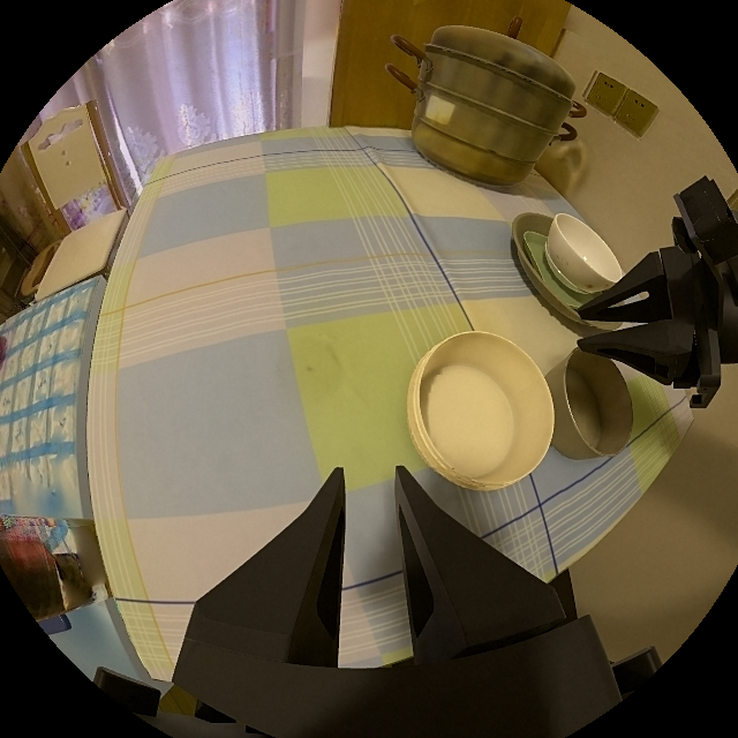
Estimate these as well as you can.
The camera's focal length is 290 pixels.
[request] Relative to the gripper, where exactly is the white bowl @ (575, 241): left/right, above/below, ahead/behind?
[reply] The displacement from the fingertips to the white bowl @ (575, 241) in the end-effector frame is 12.5 inches to the right, 4.9 inches up and 11.3 inches forward.
[request] What tool-frame translation puts the tip on the spot at (507, 348)?
[reply] To land the fingertips on the spot at (507, 348), translate the gripper 4.6 inches to the right, 0.3 inches up and 4.8 inches forward.
[request] lateral/vertical alignment correction for the spot at (663, 255)
[reply] The alignment correction needed for the spot at (663, 255) in the gripper's frame is 7.0 inches to the right and 4.1 inches up.
[request] How far would my fingertips travel in a straight line to get to the cream round bowl @ (489, 382)?
[reply] The Euclidean distance from the gripper fingertips to the cream round bowl @ (489, 382) is 7.2 inches.
